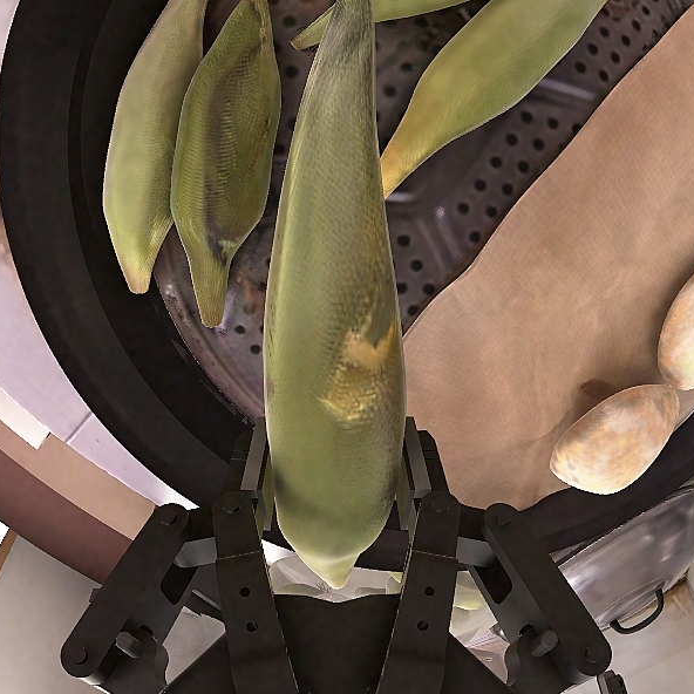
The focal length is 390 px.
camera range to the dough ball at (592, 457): 219 mm.
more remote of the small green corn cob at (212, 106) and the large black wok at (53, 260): The large black wok.
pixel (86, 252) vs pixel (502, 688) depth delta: 118 mm.
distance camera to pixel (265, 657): 60 mm.
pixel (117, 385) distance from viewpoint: 210 mm.
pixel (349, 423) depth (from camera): 101 mm.
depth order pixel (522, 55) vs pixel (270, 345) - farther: Pixel (522, 55).
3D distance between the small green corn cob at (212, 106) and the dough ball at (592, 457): 291 mm.
